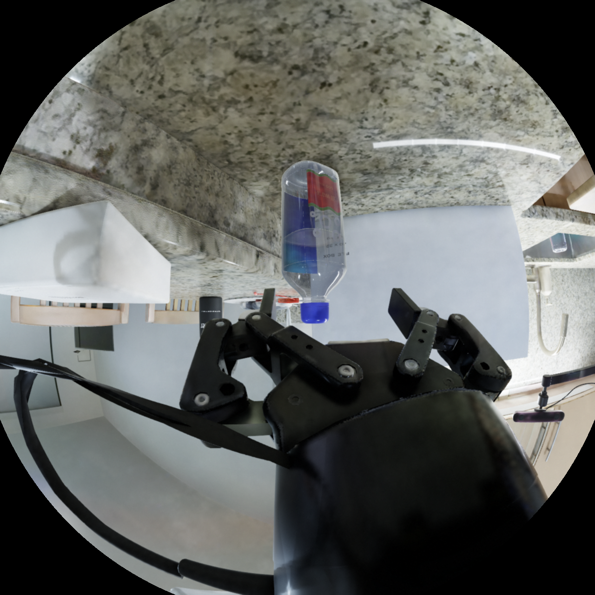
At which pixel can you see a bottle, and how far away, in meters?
[307,188], 0.209 meters

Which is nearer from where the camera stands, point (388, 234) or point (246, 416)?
point (246, 416)

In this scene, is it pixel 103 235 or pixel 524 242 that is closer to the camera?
pixel 103 235

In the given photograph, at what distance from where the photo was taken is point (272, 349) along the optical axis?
96 mm

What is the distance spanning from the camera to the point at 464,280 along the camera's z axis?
0.271 m

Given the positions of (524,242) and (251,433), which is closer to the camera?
(251,433)

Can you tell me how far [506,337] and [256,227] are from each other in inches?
16.55

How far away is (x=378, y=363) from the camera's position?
0.276 ft

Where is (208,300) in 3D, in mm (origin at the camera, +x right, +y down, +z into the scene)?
(-252, 9, 597)

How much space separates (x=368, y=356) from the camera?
0.288ft

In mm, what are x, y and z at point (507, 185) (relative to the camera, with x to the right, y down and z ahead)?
(305, -163, 187)

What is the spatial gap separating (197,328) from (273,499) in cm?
138.5

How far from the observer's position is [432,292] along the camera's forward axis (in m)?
0.293

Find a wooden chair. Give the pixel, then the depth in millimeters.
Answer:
[59,315], 401 millimeters

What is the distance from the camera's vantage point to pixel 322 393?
7.1cm

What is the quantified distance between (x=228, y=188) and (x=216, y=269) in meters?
0.100

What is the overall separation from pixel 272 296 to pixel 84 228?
11.5cm

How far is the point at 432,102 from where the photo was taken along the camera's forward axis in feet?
0.358

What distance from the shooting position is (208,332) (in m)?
0.098
